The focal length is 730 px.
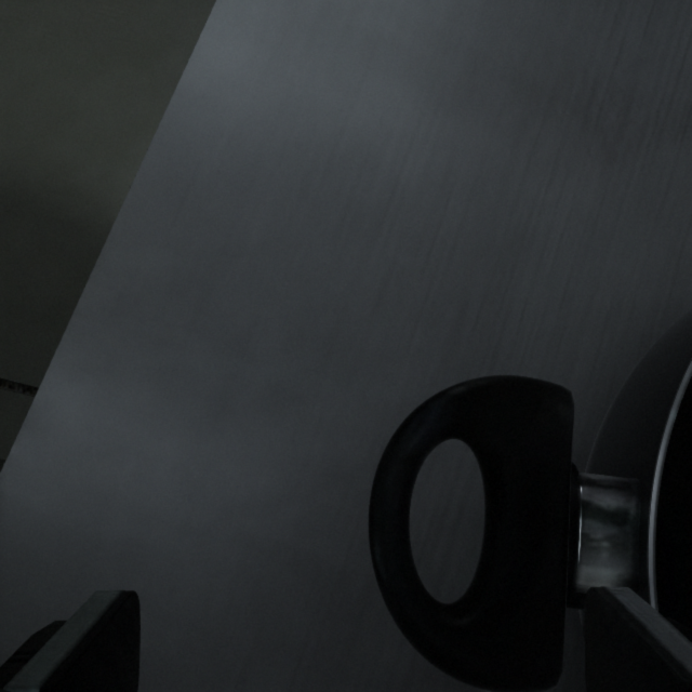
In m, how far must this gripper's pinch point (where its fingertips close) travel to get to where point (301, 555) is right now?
0.157

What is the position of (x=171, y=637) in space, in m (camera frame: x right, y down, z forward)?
(-0.068, 0.113, 0.283)

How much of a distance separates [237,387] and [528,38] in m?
0.210

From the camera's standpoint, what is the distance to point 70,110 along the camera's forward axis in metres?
1.366

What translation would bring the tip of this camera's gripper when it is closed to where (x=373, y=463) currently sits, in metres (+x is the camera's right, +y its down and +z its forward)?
(0.008, -0.003, 0.160)

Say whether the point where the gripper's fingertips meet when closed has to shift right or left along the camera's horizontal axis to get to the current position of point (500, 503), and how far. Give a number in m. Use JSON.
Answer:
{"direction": "right", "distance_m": 0.037}

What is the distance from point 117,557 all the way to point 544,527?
17.9 centimetres

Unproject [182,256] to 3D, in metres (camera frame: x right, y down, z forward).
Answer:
(-0.071, -0.039, 0.319)

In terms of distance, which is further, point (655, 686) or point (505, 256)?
point (505, 256)

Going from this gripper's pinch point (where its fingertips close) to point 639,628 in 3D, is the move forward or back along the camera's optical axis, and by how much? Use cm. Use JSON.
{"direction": "back", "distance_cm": 3.2}

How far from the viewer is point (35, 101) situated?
1.373m

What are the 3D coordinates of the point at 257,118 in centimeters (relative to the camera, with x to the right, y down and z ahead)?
(-4.0, -10.4, 33.4)

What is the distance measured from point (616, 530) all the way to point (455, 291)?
0.141 metres

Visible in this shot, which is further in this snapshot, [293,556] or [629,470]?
[293,556]

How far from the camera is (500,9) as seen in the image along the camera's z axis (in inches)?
13.56

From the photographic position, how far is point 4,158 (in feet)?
4.417

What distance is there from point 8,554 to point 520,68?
0.305 m

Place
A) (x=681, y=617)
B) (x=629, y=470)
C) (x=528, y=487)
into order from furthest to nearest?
1. (x=681, y=617)
2. (x=629, y=470)
3. (x=528, y=487)

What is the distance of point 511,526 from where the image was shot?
0.615ft

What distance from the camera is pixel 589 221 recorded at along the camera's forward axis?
319 millimetres

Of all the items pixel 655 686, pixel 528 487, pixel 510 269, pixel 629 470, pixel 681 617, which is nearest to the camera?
pixel 655 686

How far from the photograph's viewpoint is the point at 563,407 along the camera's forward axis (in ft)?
0.655

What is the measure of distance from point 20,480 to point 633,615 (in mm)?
259

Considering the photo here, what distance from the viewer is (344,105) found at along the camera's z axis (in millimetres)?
335

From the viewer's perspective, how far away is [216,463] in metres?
0.298

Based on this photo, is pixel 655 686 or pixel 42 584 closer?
pixel 655 686

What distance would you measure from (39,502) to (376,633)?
0.145 metres
